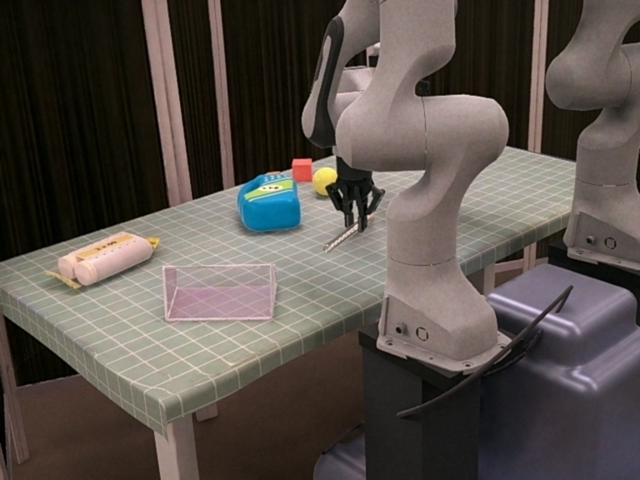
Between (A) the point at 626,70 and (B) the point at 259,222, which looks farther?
(B) the point at 259,222

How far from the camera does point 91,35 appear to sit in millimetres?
2093

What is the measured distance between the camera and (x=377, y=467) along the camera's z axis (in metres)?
1.539

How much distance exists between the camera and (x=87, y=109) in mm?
2150

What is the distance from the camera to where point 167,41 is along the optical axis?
215.9 centimetres

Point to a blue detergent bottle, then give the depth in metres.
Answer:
[280, 202], 1.894 metres

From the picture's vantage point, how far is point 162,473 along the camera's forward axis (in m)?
1.860

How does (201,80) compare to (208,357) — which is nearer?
(208,357)

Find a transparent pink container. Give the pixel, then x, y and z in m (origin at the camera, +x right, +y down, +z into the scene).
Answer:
(232, 301), at (-0.161, 0.112, 1.613)

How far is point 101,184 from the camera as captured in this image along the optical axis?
7.287 ft

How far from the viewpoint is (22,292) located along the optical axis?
1.691 meters

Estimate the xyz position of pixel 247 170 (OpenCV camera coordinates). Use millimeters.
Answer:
(-231, -221, 2789)

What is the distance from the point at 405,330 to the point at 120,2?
1174mm

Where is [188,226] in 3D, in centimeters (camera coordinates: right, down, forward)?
(-29.5, -3.1, 197.4)

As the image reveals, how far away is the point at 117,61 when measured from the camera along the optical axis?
213.6cm

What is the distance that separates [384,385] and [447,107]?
47.6 cm

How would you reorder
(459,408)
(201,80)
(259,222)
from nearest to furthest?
(459,408)
(259,222)
(201,80)

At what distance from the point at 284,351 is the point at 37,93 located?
3.371 ft

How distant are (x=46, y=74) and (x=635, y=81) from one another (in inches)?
52.17
